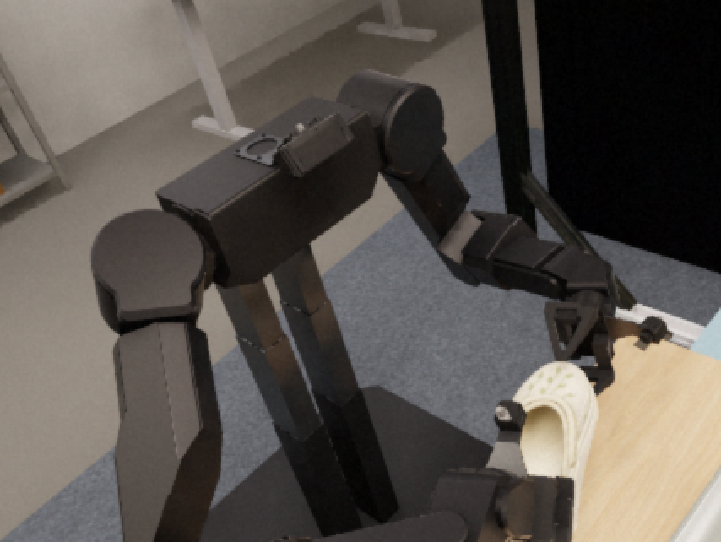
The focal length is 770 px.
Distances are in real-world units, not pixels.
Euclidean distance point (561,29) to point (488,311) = 0.84 meters
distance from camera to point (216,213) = 0.86 meters
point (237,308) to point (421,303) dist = 1.36 meters
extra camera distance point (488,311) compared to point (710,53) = 0.46 meters
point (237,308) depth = 1.13 meters
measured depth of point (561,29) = 2.18 meters
